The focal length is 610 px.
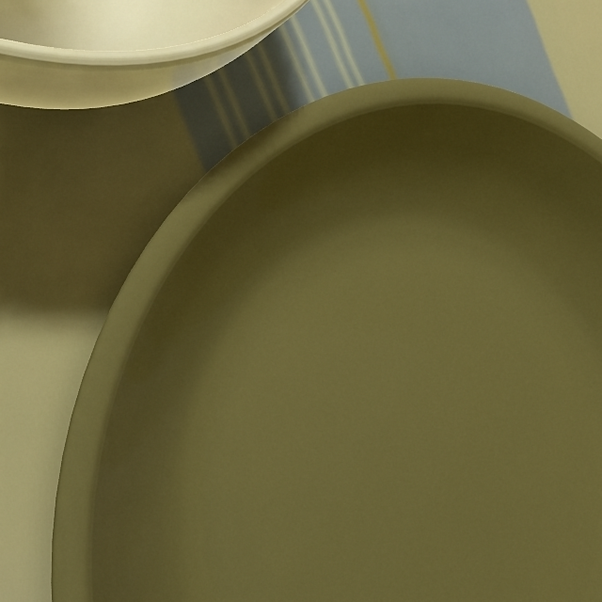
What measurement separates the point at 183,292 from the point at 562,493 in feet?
0.466

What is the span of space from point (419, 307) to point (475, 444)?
0.147ft

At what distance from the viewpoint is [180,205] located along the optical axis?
0.395ft

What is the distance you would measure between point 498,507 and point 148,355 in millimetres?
120

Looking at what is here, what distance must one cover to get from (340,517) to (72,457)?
0.266ft

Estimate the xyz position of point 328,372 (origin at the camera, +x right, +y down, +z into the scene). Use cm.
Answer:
(0.8, 1.9, 16.7)

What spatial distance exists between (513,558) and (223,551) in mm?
92

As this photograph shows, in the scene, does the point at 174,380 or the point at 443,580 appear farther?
the point at 443,580

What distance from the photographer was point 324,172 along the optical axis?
0.154 meters

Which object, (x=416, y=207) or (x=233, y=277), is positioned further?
(x=416, y=207)

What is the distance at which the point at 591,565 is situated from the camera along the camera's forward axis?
0.197 meters

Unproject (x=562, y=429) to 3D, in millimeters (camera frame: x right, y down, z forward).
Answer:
(86, 42, 201)

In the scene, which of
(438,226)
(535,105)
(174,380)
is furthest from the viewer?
(438,226)

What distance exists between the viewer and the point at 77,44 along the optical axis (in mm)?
137

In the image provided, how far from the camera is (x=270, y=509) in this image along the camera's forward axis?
154mm

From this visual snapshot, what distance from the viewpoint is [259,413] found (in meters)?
0.156

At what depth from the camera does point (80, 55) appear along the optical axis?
0.088m

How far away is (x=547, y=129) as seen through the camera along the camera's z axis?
17.1 centimetres

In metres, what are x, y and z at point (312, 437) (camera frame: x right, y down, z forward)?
(0.003, 0.036, 0.162)

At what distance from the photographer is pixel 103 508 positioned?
0.366ft

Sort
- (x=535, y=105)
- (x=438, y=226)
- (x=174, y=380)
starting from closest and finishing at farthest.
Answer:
(x=174, y=380), (x=535, y=105), (x=438, y=226)

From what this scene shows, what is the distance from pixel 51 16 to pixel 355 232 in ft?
0.303
